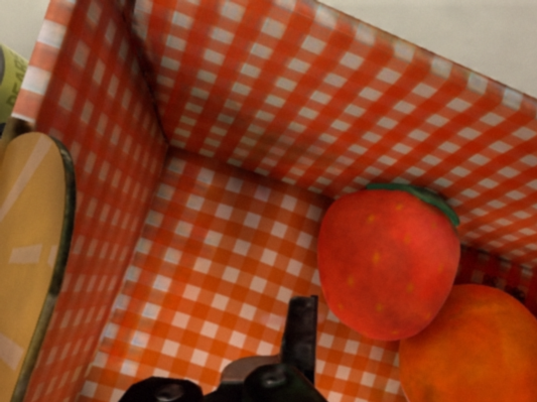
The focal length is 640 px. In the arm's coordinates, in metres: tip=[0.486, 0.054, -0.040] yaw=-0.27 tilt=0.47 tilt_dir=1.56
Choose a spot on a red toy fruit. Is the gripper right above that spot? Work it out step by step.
Red toy fruit: pixel (369, 253)
Spot straight below the gripper: (431, 323)
Offset right in the image: about -0.019 m
Offset up in the image: about 0.022 m
Image right, in the arm's axes = (cos(yaw), sin(yaw)) = (cos(-0.27), sin(-0.27)) = (0.964, -0.267)
Image up, in the arm's axes = (-sin(yaw), cos(yaw)) = (0.267, 0.964)
Move = offset right * image right + offset up * image up = -0.019 * (0.964, -0.267) + 0.022 * (0.267, 0.964) = (-0.012, 0.026) m
New position = tip + move = (0.486, 0.054) + (-0.012, 0.026) = (0.474, 0.080) m
Distance to move = sqrt((-0.012)^2 + 0.026^2) = 0.029 m
Lined up (within 0.02 m)? 0.029 >= 0.02, so no
